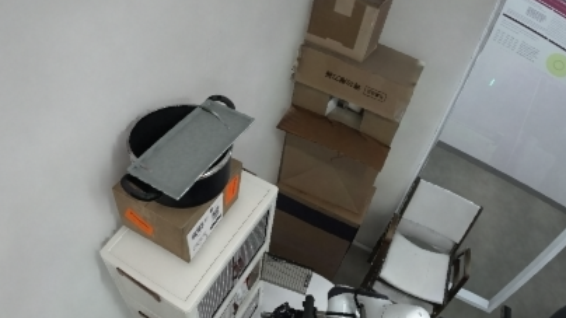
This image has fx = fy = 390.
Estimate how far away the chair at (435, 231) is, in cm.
233.6
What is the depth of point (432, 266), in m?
2.359
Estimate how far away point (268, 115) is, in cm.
170.5
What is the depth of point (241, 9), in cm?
105.3
